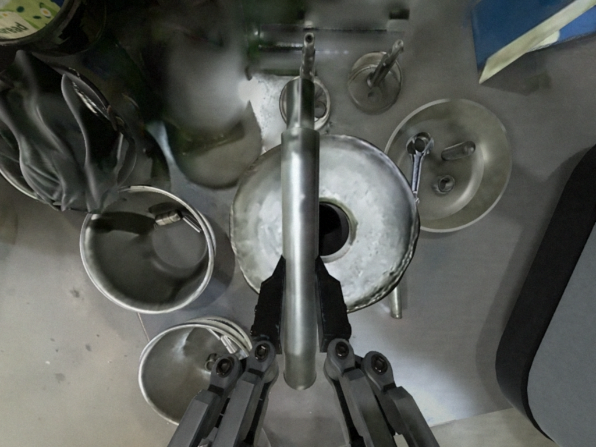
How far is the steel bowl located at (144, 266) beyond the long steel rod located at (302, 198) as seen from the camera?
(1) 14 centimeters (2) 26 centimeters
2
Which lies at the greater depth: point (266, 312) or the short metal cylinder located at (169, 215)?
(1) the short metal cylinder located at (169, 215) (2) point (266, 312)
1
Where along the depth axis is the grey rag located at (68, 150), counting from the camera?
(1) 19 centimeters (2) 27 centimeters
2
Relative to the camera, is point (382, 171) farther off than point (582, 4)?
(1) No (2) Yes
1
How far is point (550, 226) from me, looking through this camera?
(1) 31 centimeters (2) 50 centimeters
1
